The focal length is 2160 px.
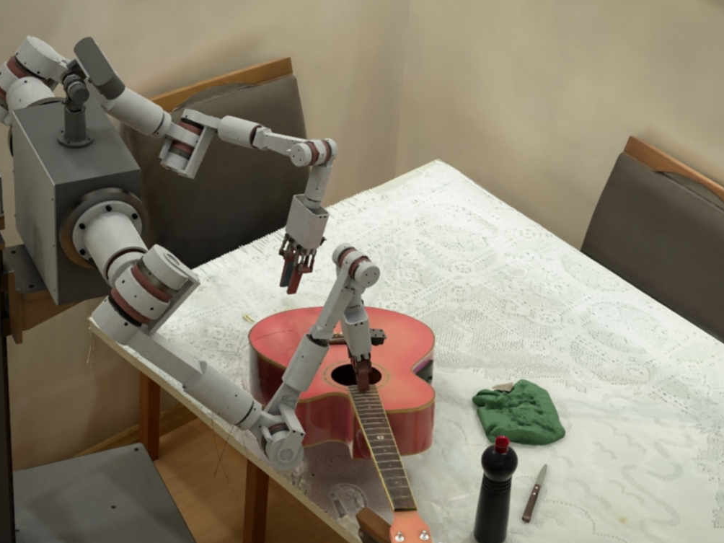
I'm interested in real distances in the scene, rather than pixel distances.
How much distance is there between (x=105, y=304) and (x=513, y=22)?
1701mm

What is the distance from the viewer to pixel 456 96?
5.39 m

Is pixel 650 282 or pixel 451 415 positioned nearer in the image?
pixel 451 415

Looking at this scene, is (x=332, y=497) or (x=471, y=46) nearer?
(x=332, y=497)

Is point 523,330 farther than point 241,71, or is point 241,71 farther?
point 241,71

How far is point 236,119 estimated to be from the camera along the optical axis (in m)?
4.45

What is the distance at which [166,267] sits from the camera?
3741mm

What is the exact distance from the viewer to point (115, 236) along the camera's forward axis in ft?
12.63

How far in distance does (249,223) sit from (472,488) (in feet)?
3.65

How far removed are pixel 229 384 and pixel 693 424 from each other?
1.09 m

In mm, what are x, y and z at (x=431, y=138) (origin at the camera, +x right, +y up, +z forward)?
(178, 341, 5519)

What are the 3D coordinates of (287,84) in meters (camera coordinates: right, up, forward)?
(-0.175, 0.440, 5.072)

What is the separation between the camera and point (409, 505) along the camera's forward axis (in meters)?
3.78

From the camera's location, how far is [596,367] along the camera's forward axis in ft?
15.09

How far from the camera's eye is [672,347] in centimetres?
467.2

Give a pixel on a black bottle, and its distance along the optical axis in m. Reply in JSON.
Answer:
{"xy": [489, 513], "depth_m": 4.074}

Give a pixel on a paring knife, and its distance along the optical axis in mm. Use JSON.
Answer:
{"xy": [534, 495], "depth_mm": 4241}

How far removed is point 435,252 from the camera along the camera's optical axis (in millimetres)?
4905

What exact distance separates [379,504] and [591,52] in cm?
131.6
